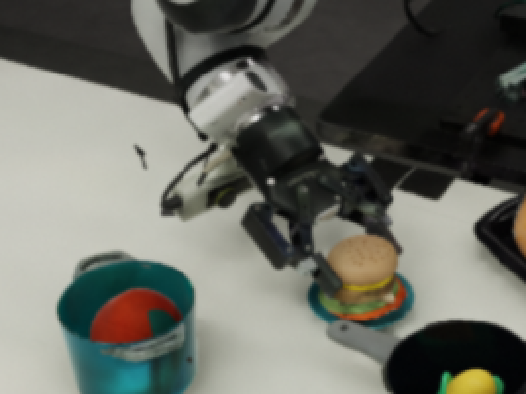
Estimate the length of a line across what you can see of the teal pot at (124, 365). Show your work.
Real size ≈ 10.8 cm
Edge pixels: (63, 334), (195, 328)
Apparent size = √((195 − 63)² + (334 − 328)²) = 132 px
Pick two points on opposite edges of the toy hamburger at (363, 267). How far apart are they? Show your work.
Real size ≈ 7.5 cm
Edge pixels: (363, 235), (363, 319)
Apparent size = 319 − 235 = 84 px
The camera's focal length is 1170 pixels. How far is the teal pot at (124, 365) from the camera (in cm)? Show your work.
Distance = focal length × real size ÷ apparent size = 1170 × 10.8 ÷ 132 = 95.7 cm
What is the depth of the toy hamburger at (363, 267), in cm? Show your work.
Distance = focal length × real size ÷ apparent size = 1170 × 7.5 ÷ 84 = 104.5 cm
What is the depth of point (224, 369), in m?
1.022
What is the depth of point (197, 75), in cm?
106.5
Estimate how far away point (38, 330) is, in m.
1.070
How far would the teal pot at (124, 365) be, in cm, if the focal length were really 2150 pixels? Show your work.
Distance = focal length × real size ÷ apparent size = 2150 × 10.8 ÷ 132 = 175.9 cm
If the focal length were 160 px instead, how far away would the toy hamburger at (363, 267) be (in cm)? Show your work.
Distance = focal length × real size ÷ apparent size = 160 × 7.5 ÷ 84 = 14.3 cm
